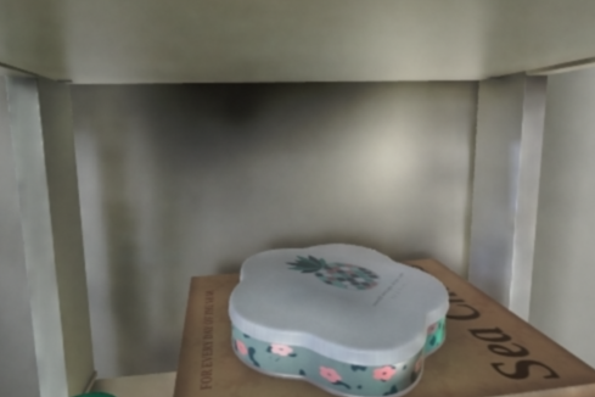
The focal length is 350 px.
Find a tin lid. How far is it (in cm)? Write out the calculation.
Position in the image: (371, 300)
Edges: (240, 275), (429, 325)
Apparent size = √((429 - 240)² + (325 - 275)²) = 196 px
Actual size ≈ 10.0 cm
Distance = focal length · actual size / apparent size = 350 · 10.0 / 196 = 17.9 cm
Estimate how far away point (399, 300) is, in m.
0.177
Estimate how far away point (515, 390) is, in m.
0.149
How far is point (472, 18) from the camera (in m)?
0.114
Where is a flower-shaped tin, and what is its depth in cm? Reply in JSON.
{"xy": [358, 389], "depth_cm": 14.4}
